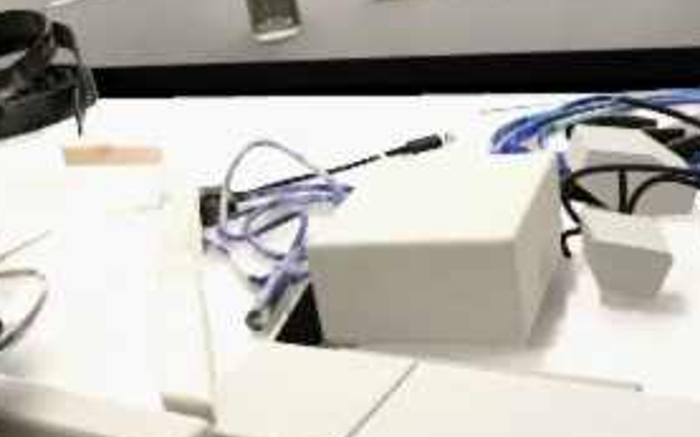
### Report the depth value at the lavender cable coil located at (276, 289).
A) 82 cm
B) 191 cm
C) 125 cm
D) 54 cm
D) 54 cm

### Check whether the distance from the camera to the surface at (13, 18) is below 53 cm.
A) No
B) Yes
A) No

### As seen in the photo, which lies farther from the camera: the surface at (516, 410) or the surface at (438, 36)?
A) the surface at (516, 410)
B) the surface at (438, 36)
B) the surface at (438, 36)

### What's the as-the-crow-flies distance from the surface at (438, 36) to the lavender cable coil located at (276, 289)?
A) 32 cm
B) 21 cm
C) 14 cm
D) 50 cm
D) 50 cm

